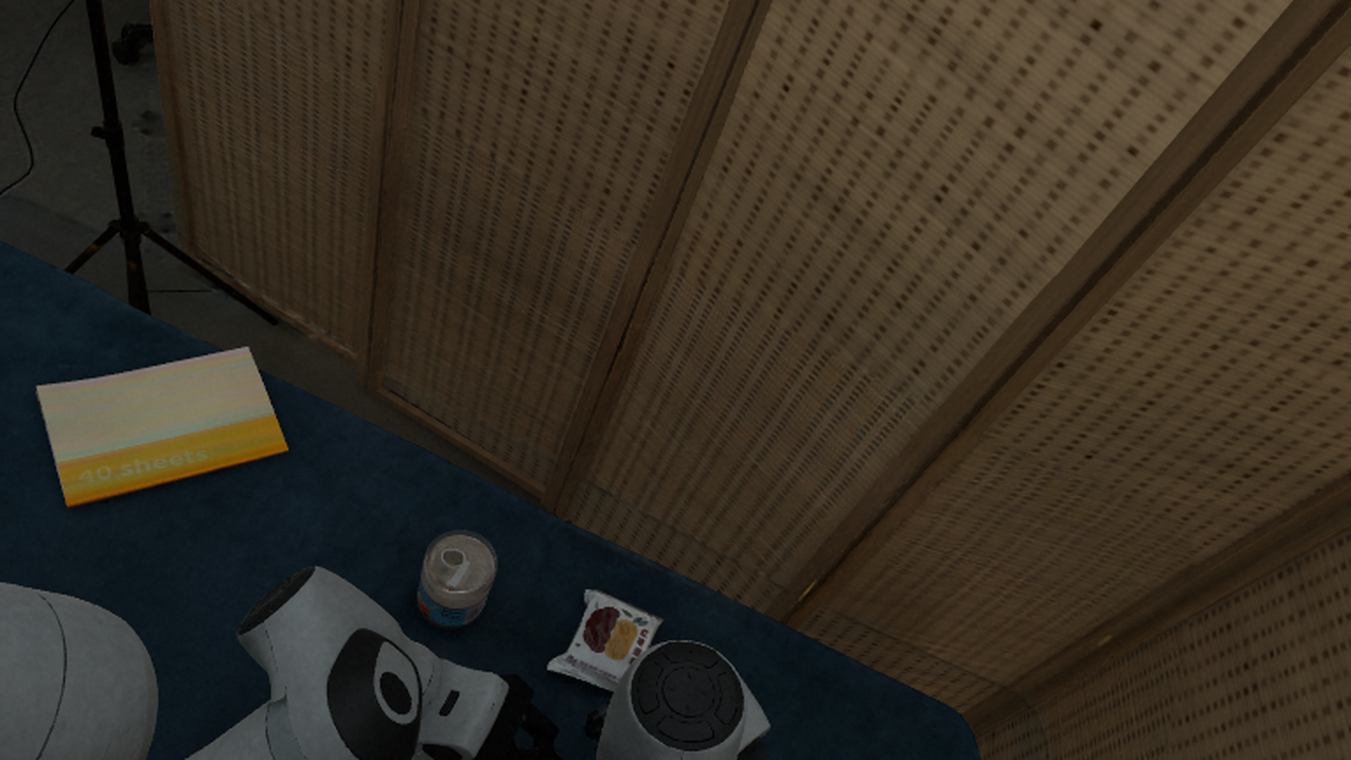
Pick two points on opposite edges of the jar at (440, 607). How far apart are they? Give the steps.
Actual span ≈ 6.2 cm
Edges: (417, 602), (478, 615)
Span in the image = √((478 − 417)² + (615 − 602)²) = 62 px
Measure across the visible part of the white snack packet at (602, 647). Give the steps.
Actual span ≈ 9.4 cm
Edges: (585, 681), (625, 602)
Span in the image = √((625 − 585)² + (681 − 602)²) = 89 px
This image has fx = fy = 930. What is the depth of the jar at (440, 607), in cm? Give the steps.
Depth = focal length × actual span ÷ span in the image = 930 × 6.2 ÷ 62 = 93.0 cm
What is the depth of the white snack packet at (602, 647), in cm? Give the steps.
Depth = focal length × actual span ÷ span in the image = 930 × 9.4 ÷ 89 = 98.2 cm
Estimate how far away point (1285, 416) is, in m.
1.10
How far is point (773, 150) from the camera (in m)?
1.17
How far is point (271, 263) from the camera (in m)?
1.94
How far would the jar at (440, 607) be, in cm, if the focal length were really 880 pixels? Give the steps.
Depth = focal length × actual span ÷ span in the image = 880 × 6.2 ÷ 62 = 88.0 cm
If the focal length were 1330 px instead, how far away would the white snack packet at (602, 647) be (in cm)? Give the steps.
Depth = focal length × actual span ÷ span in the image = 1330 × 9.4 ÷ 89 = 140.5 cm
